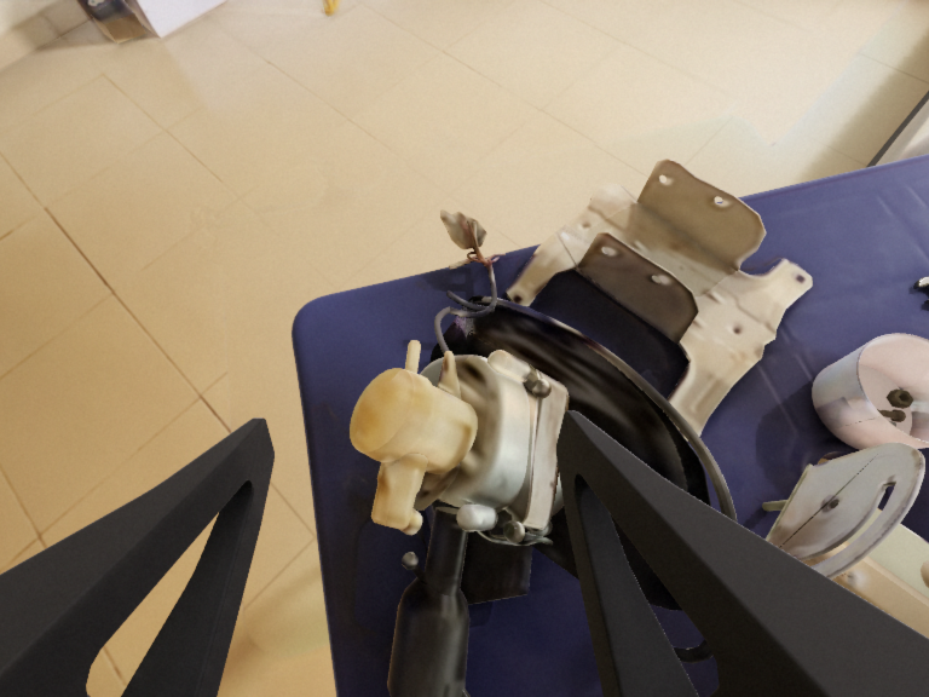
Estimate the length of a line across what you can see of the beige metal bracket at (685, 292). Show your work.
Physical size ≈ 15.5 cm
Opposite edges: (577, 215), (764, 349)
Size in pixels = sqrt((764 - 577)^2 + (349 - 215)^2) = 230 px
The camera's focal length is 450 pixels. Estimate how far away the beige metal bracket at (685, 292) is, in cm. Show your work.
Depth = focal length * physical size / size in pixels = 450 * 15.5 / 230 = 30.3 cm
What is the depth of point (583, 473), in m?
0.096
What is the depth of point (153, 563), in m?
0.068
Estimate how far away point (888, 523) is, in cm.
16.6
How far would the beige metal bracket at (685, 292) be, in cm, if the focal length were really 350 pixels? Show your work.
Depth = focal length * physical size / size in pixels = 350 * 15.5 / 230 = 23.6 cm
